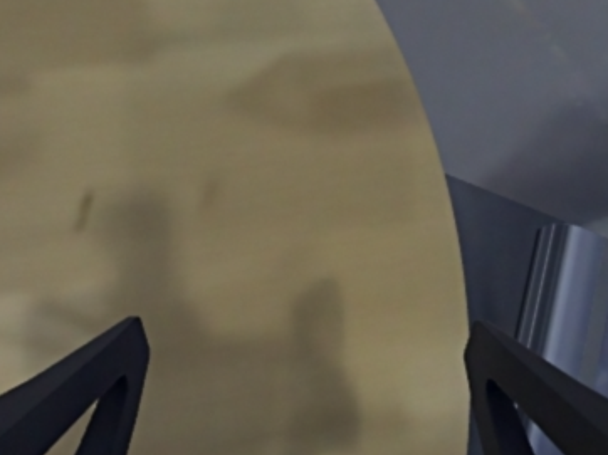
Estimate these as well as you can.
If the end effector travels 30 centimetres straight along where it's pointed, does it stop short of the spot at (375, 88)?
No
By how much should the gripper move forward to bring its tips level with the spot at (52, 185)?
10.4 centimetres
sideways offset the spot at (52, 185) vs gripper
12.0 centimetres to the left
How far must I translate sideways so my jaws align with the spot at (375, 88)?
3.5 centimetres to the right
